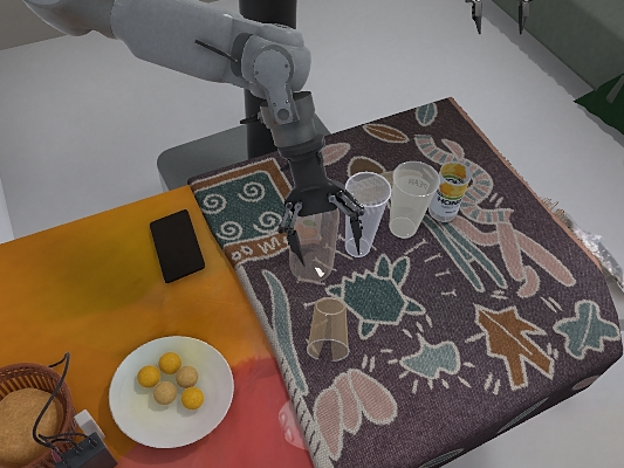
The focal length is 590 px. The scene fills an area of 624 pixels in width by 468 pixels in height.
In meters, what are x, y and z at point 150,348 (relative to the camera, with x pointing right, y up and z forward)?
(-0.274, -0.193, 0.999)

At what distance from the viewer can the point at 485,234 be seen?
119.9 centimetres

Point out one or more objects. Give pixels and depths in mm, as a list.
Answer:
- black phone (177, 235): 1165 mm
- translucent container (423, 179): 1129 mm
- translucent brownish cup (328, 312): 1009 mm

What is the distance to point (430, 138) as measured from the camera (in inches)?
53.23

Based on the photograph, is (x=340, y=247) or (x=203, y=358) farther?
(x=340, y=247)

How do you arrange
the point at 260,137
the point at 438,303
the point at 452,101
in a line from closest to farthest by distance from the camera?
1. the point at 438,303
2. the point at 452,101
3. the point at 260,137

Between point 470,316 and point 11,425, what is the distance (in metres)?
0.776

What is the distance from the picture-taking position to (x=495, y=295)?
1.115 m

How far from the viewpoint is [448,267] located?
114.8 centimetres

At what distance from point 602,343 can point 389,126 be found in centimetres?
63.5

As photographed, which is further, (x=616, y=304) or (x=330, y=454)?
(x=616, y=304)

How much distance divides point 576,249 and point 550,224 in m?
0.073

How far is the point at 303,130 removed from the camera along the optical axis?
82.4 cm

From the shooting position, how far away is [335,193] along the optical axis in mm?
871

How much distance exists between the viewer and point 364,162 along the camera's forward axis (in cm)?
130.3

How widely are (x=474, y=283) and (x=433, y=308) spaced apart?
10.1cm

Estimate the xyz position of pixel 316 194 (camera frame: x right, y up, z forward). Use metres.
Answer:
(0.007, 0.058, 0.873)

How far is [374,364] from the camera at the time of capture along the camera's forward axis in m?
1.020
